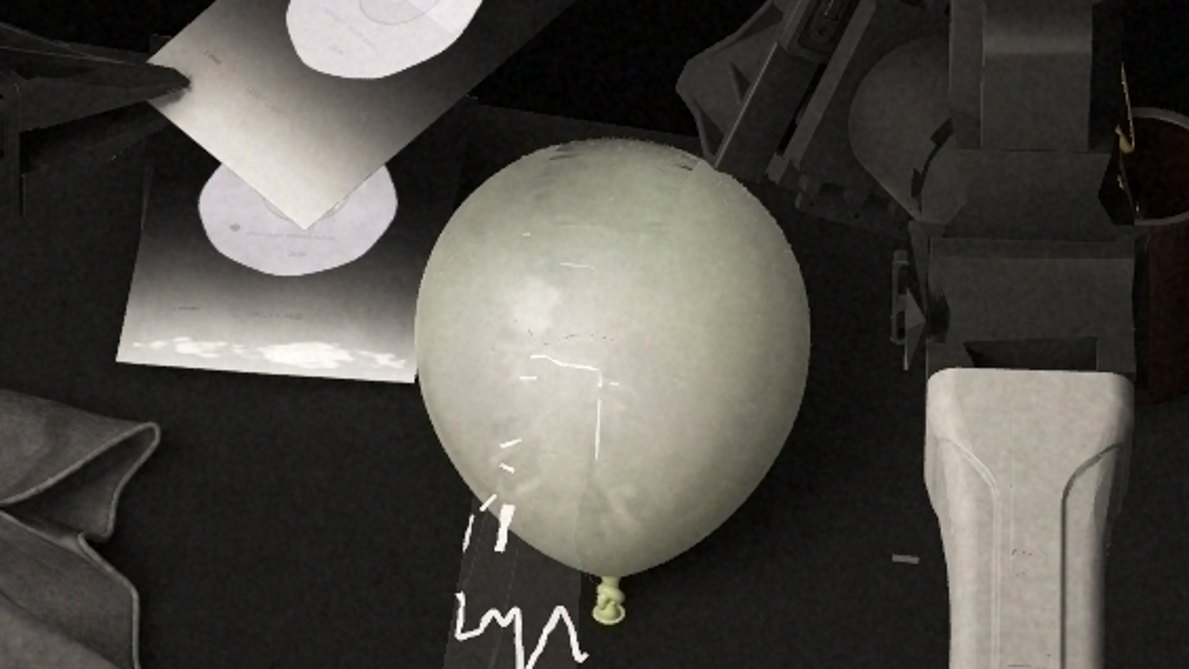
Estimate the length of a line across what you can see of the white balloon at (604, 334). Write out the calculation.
Actual span ~ 16.8 cm
Opposite edges: (471, 195), (754, 490)
Span in the image = sqrt((754 - 471)**2 + (490 - 195)**2) = 409 px
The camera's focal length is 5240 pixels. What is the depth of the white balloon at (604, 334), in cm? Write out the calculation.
Depth = focal length * actual span / span in the image = 5240 * 16.8 / 409 = 215.2 cm
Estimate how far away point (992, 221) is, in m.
1.724
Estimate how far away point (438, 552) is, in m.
2.212
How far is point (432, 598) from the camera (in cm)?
219.2
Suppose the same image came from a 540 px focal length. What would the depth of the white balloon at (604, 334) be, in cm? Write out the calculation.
Depth = focal length * actual span / span in the image = 540 * 16.8 / 409 = 22.2 cm
